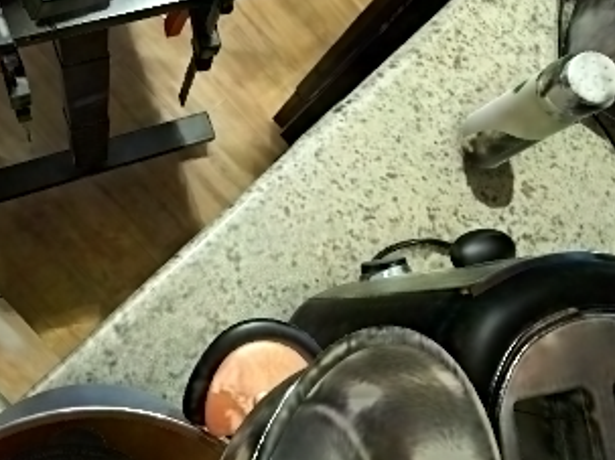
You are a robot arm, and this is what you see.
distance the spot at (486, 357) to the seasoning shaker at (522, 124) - 26.4 cm
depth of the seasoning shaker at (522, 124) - 44.3 cm
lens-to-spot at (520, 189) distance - 51.3 cm
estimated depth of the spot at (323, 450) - 15.3 cm
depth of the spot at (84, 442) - 28.5 cm
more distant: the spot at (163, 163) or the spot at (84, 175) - the spot at (163, 163)
